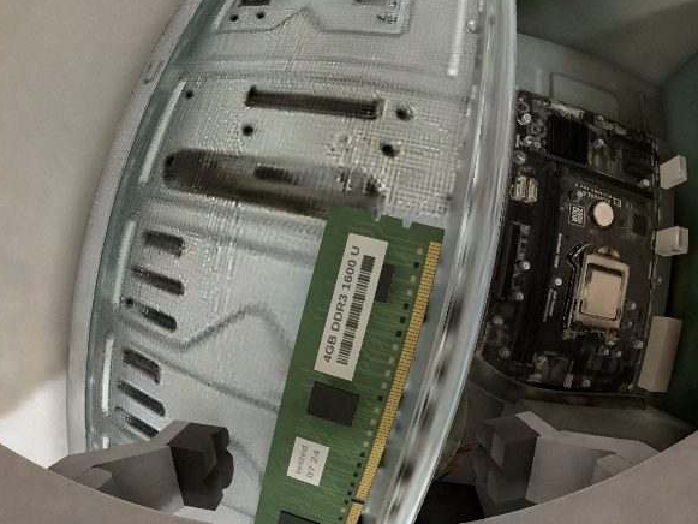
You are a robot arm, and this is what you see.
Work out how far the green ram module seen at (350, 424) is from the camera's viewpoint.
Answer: 8.1cm
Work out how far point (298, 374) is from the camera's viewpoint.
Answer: 8.5cm
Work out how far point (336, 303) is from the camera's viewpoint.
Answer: 8.4cm
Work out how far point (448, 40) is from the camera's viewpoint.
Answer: 8.7cm
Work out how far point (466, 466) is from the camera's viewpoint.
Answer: 22.6cm
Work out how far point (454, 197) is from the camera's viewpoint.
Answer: 8.5cm
